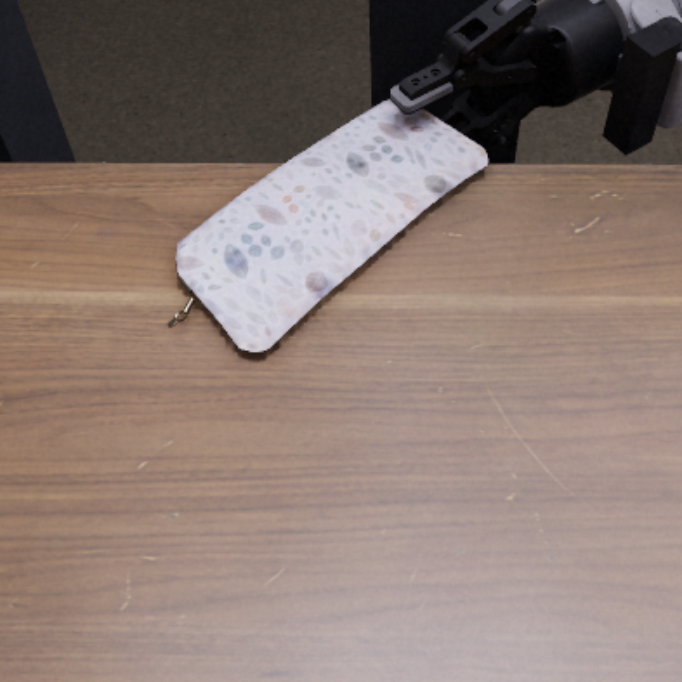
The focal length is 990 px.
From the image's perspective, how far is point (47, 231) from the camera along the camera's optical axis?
2.083ft

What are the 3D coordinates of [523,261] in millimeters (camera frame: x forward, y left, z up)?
(604, -112, 49)

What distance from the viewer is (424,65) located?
0.874 meters

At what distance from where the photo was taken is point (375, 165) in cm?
64.0

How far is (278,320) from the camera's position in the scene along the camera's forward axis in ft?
1.886

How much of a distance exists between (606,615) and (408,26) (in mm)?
544

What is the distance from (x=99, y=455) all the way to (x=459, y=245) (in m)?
0.248

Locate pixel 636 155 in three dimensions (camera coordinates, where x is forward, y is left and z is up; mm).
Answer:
(1838, -553, 349)

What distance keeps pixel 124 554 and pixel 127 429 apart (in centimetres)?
7.3

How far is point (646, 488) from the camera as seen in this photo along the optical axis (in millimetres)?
516

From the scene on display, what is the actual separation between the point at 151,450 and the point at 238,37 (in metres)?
1.693

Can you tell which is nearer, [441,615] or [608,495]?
[441,615]

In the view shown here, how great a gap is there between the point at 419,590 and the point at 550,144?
1502 mm

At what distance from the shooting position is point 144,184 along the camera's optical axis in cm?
65.5

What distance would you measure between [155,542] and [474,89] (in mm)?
382

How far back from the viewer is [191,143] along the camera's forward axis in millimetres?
1905

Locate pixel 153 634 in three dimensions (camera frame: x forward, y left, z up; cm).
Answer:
(48.5, 9.0, -14.1)

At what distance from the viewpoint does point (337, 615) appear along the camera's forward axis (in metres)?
0.486

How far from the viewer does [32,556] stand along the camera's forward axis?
0.511 meters
